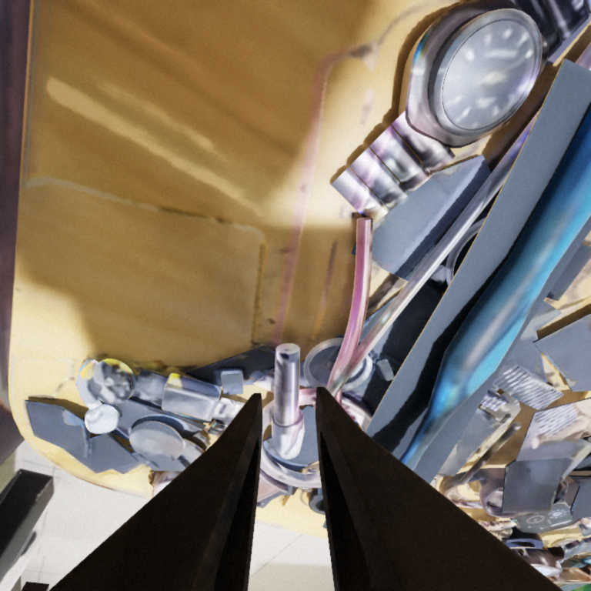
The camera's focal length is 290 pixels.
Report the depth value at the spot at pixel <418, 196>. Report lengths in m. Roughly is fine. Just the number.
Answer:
0.09
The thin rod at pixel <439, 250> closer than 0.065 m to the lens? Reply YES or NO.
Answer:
NO
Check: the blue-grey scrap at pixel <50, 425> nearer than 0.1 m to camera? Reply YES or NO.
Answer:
NO
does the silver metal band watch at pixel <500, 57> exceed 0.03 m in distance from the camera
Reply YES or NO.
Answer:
YES
